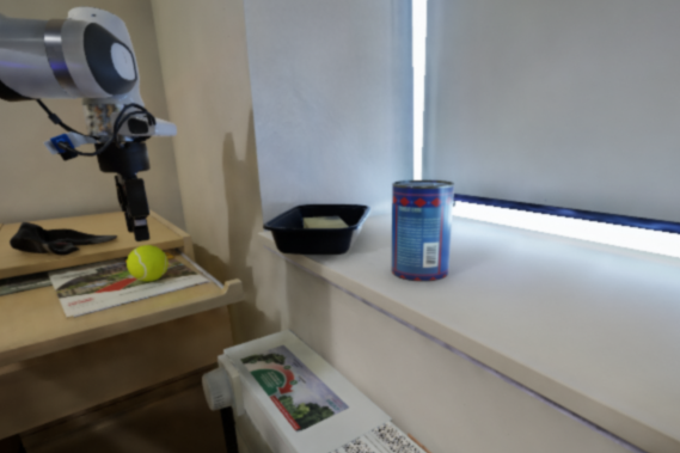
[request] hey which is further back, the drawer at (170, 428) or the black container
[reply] drawer
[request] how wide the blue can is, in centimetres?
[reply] 7.1
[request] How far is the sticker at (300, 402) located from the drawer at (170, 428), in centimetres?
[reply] 63.6
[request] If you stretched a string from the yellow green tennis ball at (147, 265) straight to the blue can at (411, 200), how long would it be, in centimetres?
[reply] 50.5
